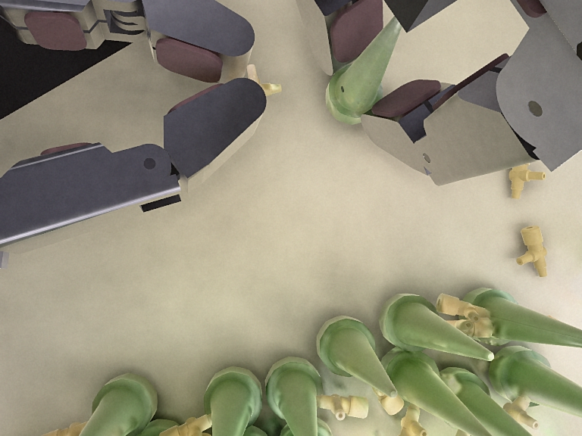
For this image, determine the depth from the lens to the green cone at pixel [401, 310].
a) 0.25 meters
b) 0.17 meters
a)
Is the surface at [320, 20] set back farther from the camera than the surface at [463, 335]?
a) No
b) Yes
b)
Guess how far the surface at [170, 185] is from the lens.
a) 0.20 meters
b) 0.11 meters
a)
